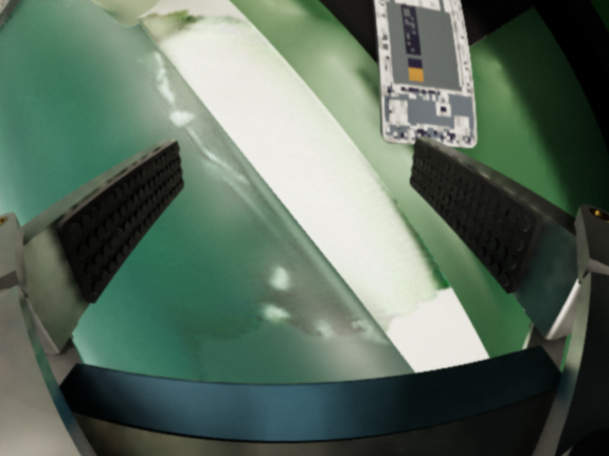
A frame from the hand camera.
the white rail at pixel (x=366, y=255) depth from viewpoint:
0.195m
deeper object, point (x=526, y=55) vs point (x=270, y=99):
Point (x=526, y=55)
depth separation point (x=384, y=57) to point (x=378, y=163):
0.037m
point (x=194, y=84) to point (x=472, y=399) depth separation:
0.155m
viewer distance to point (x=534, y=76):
0.224m
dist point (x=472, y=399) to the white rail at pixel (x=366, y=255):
0.178m
